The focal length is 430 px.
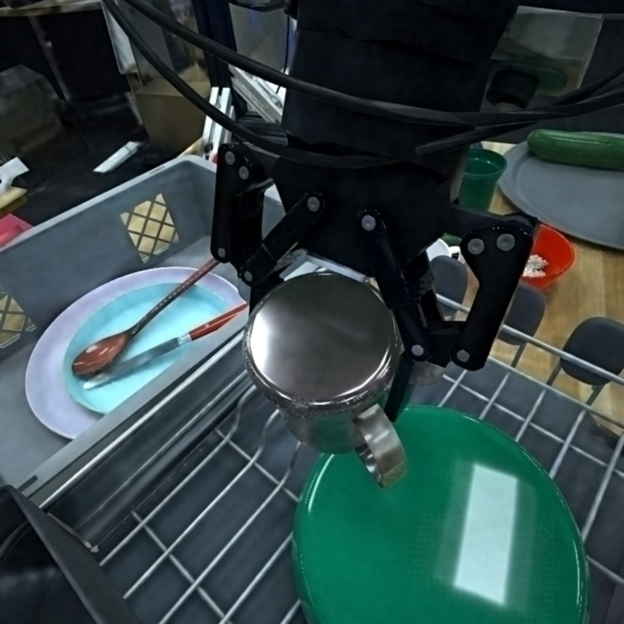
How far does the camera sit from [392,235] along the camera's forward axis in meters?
0.169

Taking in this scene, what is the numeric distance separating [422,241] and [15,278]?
18.71 inches

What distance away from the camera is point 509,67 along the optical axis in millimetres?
194

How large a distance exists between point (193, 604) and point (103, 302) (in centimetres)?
38.0

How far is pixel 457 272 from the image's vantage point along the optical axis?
1.173ft

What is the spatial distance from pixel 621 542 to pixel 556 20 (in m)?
0.334

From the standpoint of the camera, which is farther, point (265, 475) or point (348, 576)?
point (265, 475)

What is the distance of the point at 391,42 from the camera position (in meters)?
0.128

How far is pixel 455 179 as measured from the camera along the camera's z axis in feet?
0.524

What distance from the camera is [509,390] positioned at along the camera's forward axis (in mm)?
401

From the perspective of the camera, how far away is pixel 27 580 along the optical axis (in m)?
0.262

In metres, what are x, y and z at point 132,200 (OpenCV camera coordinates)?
(-0.222, -0.138, 0.529)

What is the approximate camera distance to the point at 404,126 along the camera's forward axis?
0.456 feet

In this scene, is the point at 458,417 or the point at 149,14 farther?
the point at 458,417

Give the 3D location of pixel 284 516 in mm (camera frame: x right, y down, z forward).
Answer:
(-21, 157, 330)

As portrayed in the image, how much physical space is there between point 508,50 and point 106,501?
352mm

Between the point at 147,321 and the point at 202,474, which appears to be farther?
the point at 147,321
